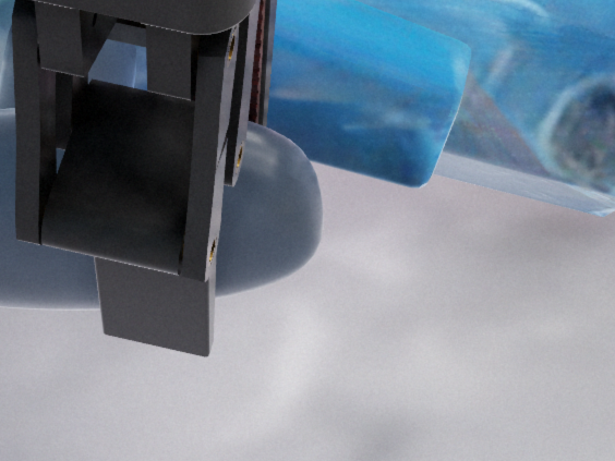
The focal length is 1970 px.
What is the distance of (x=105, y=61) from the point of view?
434 millimetres

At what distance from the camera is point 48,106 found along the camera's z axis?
315 mm

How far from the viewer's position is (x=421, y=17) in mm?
464

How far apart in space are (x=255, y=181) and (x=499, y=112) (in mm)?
107

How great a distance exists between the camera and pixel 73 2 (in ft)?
0.921

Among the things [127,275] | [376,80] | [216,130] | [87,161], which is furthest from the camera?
[376,80]

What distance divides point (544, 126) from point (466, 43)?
31mm

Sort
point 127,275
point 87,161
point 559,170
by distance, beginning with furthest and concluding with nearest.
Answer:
point 559,170 → point 127,275 → point 87,161

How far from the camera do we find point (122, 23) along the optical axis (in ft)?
1.038

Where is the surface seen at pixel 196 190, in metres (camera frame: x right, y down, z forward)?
(-0.018, -0.006, 0.315)

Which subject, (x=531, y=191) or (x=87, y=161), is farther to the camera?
(x=531, y=191)

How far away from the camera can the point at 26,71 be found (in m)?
0.303

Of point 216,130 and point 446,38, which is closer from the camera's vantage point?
point 216,130

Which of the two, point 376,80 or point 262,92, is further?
point 376,80

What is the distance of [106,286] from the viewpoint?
39.1 centimetres

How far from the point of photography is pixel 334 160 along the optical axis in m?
0.464

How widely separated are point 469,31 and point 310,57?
0.137 feet

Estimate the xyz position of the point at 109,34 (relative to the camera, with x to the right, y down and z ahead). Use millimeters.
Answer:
(-32, -32, 319)

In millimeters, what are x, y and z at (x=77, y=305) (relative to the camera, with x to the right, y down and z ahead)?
(-49, 16, 420)

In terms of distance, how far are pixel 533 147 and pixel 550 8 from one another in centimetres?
4.0

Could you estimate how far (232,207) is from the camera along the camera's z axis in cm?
39.3

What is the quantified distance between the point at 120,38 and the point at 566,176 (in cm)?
19.6
